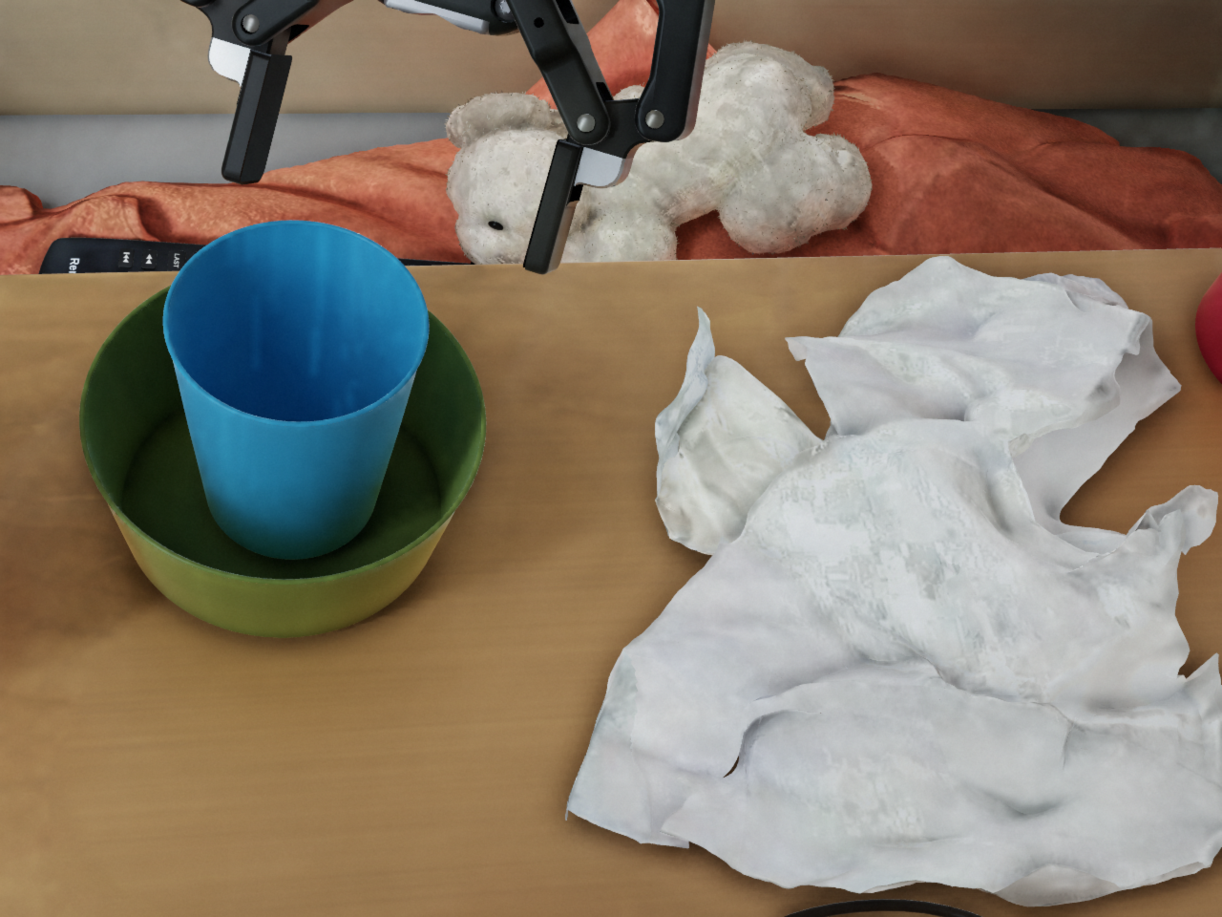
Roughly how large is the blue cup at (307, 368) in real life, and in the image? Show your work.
Physical size ≈ 10.1 cm
Edges: (269, 221), (352, 539)
Size in pixels = sqrt((352 - 269)^2 + (539 - 221)^2) = 329 px
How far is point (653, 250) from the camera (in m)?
1.005
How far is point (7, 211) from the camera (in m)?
1.026
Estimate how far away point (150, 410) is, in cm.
71.6
